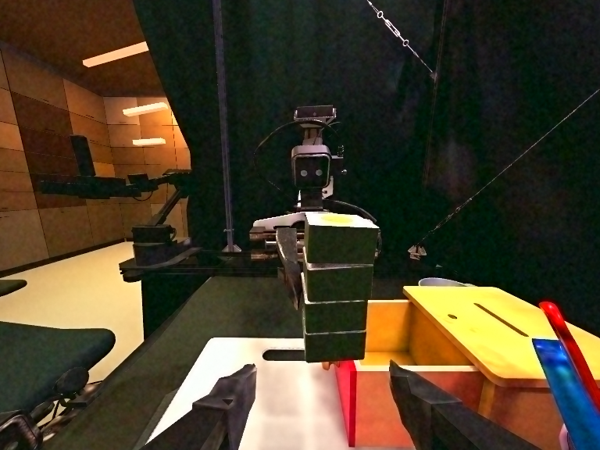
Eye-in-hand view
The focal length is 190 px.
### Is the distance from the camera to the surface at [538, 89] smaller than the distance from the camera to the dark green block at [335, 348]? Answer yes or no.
no

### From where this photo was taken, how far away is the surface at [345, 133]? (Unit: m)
0.713 metres

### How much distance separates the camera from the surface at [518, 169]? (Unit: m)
0.423 metres

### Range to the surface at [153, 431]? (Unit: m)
0.199 metres

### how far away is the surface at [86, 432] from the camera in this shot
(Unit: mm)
203 millimetres

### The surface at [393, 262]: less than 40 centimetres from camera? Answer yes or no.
no

